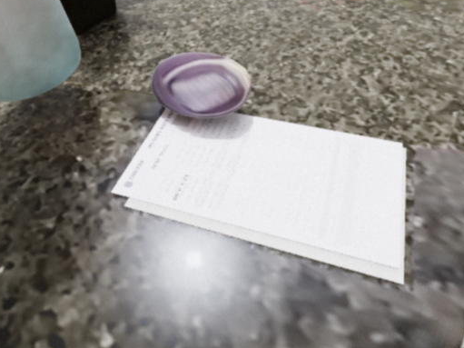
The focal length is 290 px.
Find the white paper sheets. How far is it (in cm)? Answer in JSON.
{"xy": [346, 171], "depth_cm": 23.7}
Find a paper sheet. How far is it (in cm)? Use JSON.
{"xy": [251, 235], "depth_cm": 21.2}
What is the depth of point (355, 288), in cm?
18.9
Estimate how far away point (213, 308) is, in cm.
18.8
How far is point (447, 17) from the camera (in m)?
0.35
